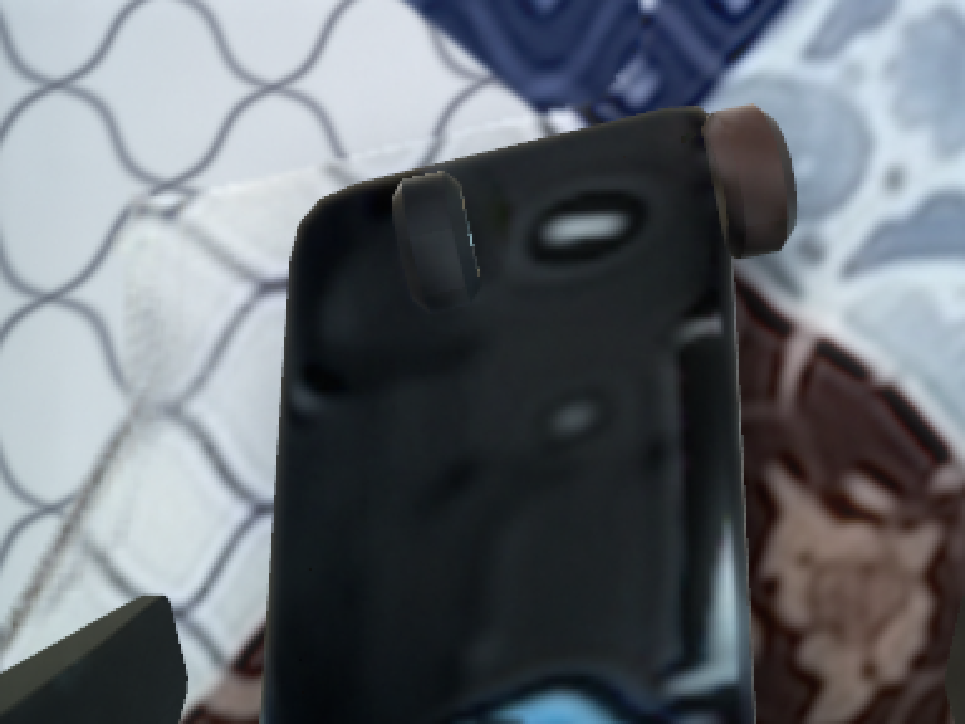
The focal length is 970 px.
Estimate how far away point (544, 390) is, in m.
0.14
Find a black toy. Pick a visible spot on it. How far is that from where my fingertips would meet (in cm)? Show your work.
Where the fingertips would meet: pixel (564, 635), depth ≈ 11.2 cm
Black toy: pixel (581, 355), depth ≈ 13.8 cm
Forward = object depth - fingertip depth = 13.8 - 11.2 = 2.6 cm
Right of the fingertips ≈ 0.3 cm
Down from the fingertips ≈ -3.3 cm
Total distance = √(forward² + right² + down²) = √(2.6² + 0.3² + (-3.3)²) = 4.2 cm
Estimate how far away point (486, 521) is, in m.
0.14
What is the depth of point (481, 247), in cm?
13.9
